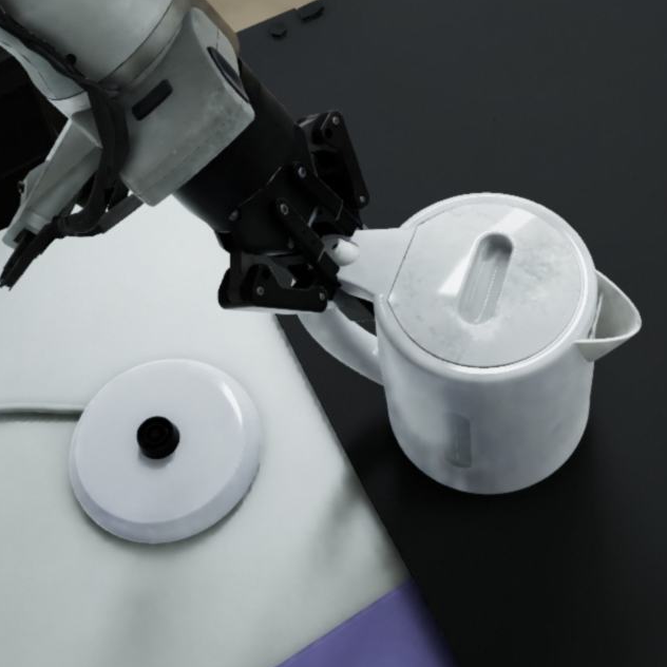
> Which is more close to camera, the white electric kettle near 508,339 or the kettle cord near 6,406?
1) the white electric kettle
2) the kettle cord
1)
> Looking at this photo, is the surface at 75,502 or the surface at 166,48 farther from where the picture was taken?
1) the surface at 166,48
2) the surface at 75,502
2)
> What's the depth to the surface at 320,56?
1) 48cm
2) 95cm
2)
> Camera-to-surface at 48,320 range?
1) 87cm
2) 171cm
1)
> In this picture, how far from the camera is the surface at 80,490?
1) 79cm
2) 135cm
1)
> Which object, the surface at 297,323 or the surface at 114,206, has more distance to the camera?
1) the surface at 297,323
2) the surface at 114,206
1)
